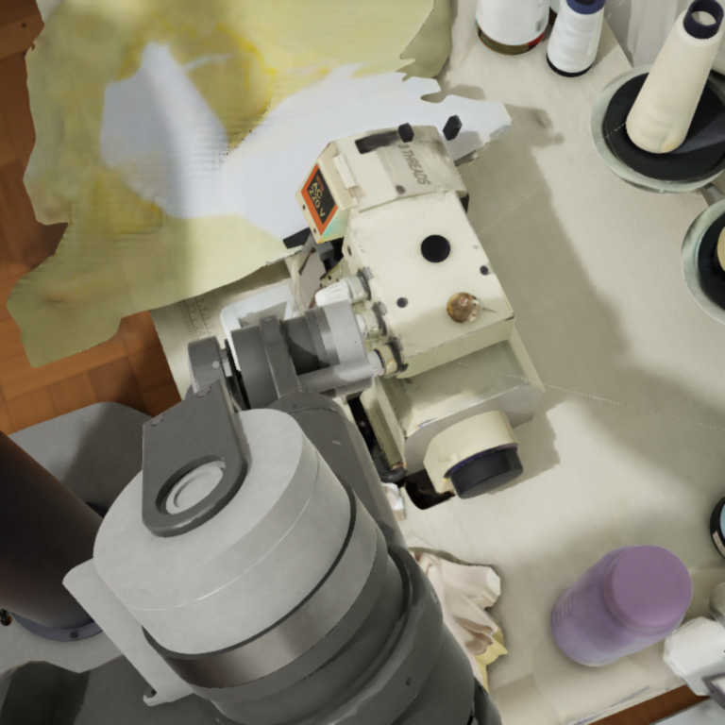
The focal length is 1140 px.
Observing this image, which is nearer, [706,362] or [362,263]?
[362,263]

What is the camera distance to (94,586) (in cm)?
35.1

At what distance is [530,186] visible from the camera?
1123 millimetres

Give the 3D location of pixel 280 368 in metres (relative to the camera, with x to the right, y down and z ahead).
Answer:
(-0.045, 0.003, 0.626)

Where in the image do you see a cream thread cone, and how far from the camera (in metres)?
(665, 136), 0.960 metres

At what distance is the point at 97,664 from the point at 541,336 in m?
0.971

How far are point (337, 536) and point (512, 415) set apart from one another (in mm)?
678

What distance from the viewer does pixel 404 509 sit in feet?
3.346

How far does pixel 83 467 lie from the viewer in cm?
180.1

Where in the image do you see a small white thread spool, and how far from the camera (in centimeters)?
[569,22], 109.0 centimeters

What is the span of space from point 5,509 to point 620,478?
627 millimetres

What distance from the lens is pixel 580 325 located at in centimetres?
107.4

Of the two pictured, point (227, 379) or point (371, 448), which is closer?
point (227, 379)

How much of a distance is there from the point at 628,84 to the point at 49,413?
118.3 centimetres

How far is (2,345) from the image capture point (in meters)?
1.905

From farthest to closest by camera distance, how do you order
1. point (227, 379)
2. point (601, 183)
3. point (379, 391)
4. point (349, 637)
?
1. point (601, 183)
2. point (379, 391)
3. point (227, 379)
4. point (349, 637)

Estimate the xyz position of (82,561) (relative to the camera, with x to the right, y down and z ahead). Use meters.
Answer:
(-0.367, 0.261, 1.490)

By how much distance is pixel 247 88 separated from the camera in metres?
1.094

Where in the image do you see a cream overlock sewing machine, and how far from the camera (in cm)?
(412, 172), 91.2 cm

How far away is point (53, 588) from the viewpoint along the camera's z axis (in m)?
1.450
